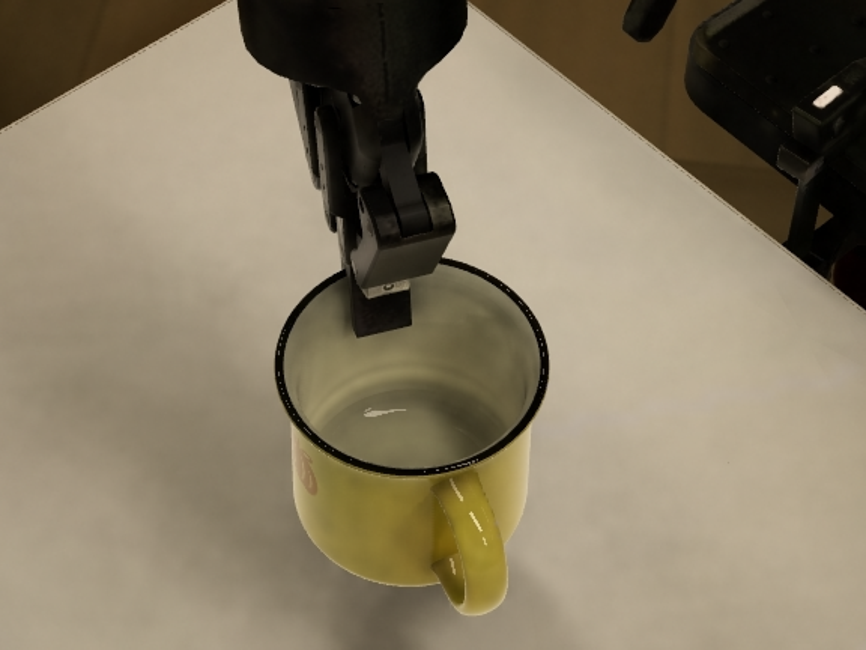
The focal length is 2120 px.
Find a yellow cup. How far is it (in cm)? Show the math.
Location: (445, 497)
Endpoints: (281, 403), (529, 450)
Apparent size = √((529 - 281)² + (450 - 403)²) = 252 px
Physical size ≈ 9.2 cm
Depth = focal length · physical size / apparent size = 2120 · 9.2 / 252 = 77.4 cm
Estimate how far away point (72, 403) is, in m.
0.89
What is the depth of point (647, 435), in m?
0.89
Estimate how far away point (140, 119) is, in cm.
98.8
